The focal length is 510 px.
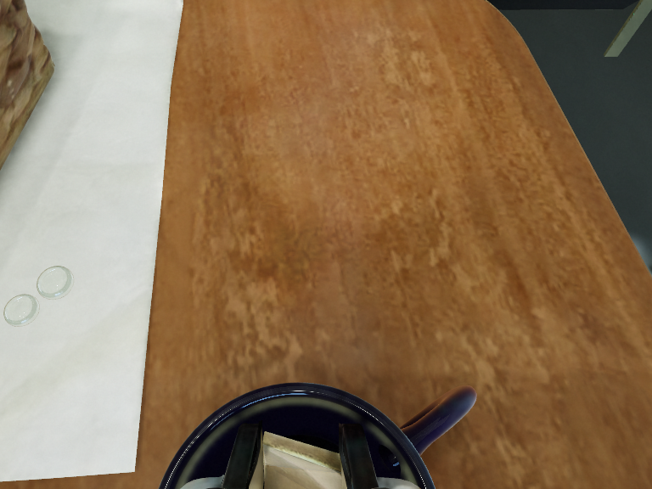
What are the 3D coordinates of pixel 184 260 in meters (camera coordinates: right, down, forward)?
(-0.079, 0.009, 0.283)

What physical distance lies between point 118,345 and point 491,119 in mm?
265

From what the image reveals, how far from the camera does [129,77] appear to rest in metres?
0.344

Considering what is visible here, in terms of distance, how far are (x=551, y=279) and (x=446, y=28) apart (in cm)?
20.4

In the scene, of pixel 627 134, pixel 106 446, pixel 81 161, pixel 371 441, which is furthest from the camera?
pixel 627 134

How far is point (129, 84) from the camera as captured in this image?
0.341 meters

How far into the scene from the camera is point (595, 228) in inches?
11.93

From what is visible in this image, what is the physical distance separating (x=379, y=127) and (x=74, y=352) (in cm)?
22.2

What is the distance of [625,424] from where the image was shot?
25.2 cm

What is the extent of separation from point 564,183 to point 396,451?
0.227 meters

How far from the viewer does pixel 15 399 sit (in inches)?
9.57

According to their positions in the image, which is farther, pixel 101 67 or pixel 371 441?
pixel 101 67

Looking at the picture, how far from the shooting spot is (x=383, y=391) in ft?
0.833

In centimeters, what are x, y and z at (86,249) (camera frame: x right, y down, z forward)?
(-13.5, 0.3, 28.3)

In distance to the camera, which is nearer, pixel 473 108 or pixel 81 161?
pixel 81 161

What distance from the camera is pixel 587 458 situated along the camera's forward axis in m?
0.244

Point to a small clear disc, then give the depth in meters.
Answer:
[16, 312], 0.254 meters

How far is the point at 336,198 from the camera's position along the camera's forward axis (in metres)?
0.306
